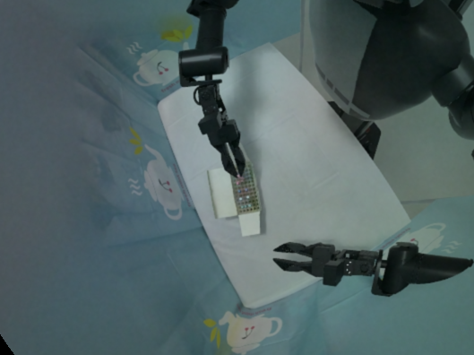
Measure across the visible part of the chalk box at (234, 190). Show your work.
Actual span ~ 16.6 cm
Edges: (210, 195), (257, 186)
Span in the image = sqrt((257 - 210)**2 + (195 - 186)**2) = 48 px
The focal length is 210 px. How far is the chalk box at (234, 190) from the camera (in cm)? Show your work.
Depth = focal length * actual span / span in the image = 210 * 16.6 / 48 = 72.6 cm
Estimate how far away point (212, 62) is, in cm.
47.1
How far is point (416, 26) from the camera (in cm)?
18.1
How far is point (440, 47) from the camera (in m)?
0.176
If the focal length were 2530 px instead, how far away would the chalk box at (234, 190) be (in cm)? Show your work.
Depth = focal length * actual span / span in the image = 2530 * 16.6 / 48 = 875.0 cm
